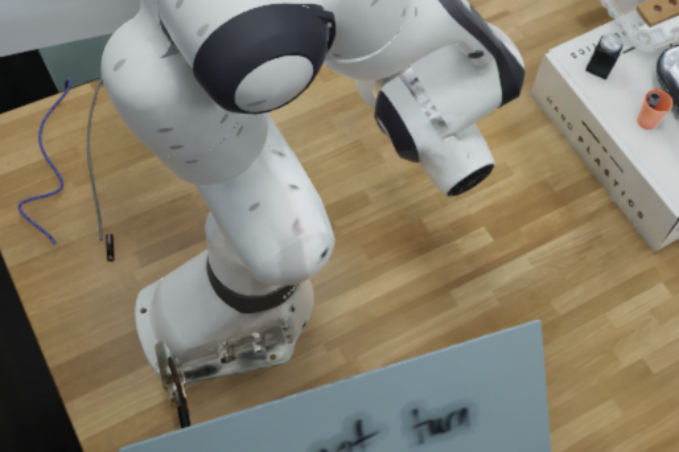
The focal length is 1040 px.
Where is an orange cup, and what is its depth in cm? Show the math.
Position in the image: (655, 115)
Endpoints: (644, 129), (663, 91)
Apparent size = sqrt((663 - 644)^2 + (129 - 91)^2) = 42 px
Physical size: about 6.2 cm
Distance = focal length * physical size / apparent size = 1040 * 6.2 / 42 = 153.5 cm
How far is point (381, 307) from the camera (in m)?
1.452
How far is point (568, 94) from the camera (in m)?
1.564
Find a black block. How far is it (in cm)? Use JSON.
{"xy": [603, 57], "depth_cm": 152.5}
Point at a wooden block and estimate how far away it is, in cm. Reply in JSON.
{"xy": [645, 8], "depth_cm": 162.6}
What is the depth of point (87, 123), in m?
1.546
